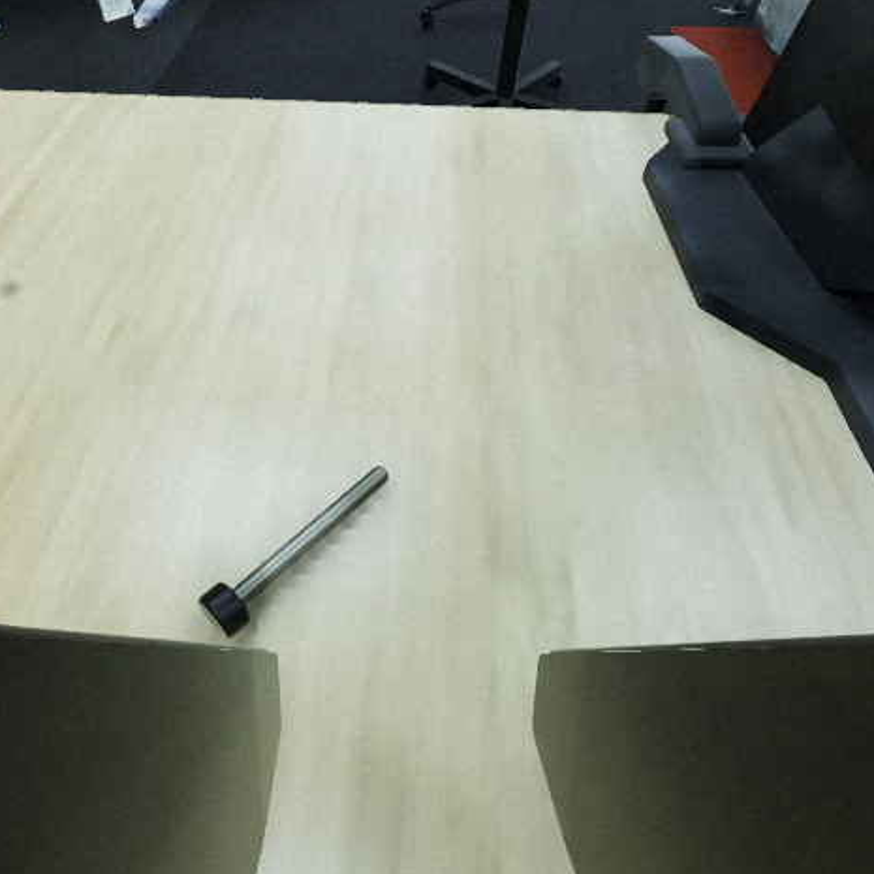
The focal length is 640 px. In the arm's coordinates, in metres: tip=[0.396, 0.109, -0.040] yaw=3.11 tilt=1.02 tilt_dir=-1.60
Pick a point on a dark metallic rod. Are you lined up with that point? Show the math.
Dark metallic rod: pixel (228, 608)
Going straight down, the gripper lands at: (400, 754)
Error right in the picture ≈ -0.031 m
Error up in the picture ≈ 0.022 m
Picture right, in the arm's axes = (cos(yaw), sin(yaw)) = (cos(3.11), sin(3.11)) = (-1.000, 0.032)
Picture up, in the arm's axes = (-sin(yaw), cos(yaw)) = (-0.032, -1.000)
Move = error right * picture right + error up * picture up = -0.031 * (-1.000, 0.032) + 0.022 * (-0.032, -1.000) = (0.030, -0.023) m
Target = tip + move = (0.396, 0.109) + (0.030, -0.023) = (0.426, 0.086) m
Length of the move = sqrt(0.030^2 + (-0.023)^2) = 0.038 m
Lined up (within 0.02 m)? 0.038 >= 0.02, so no
